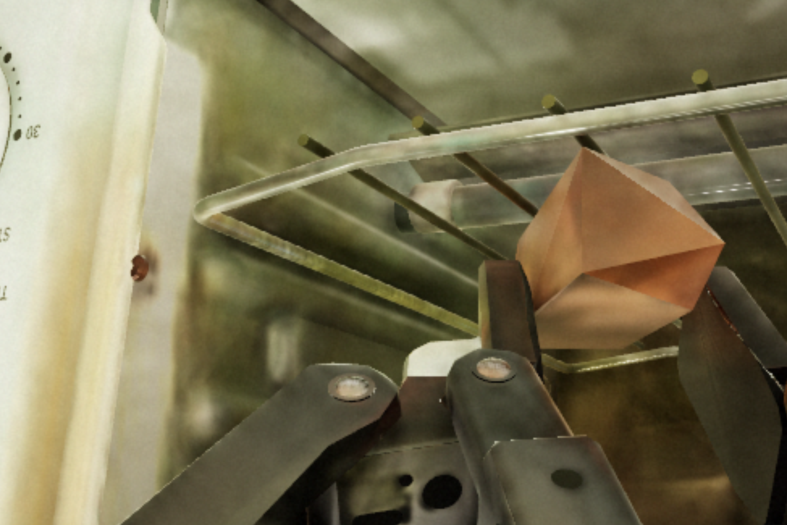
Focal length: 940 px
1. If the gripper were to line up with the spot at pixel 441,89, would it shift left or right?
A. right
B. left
B.
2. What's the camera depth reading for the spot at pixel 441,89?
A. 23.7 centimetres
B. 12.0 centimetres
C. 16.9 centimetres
A.
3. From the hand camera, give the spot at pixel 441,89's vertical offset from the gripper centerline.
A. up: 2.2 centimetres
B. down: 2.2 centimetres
A.
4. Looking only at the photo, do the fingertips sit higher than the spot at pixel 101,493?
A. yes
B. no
A.
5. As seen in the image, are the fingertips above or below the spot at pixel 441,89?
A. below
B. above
A.
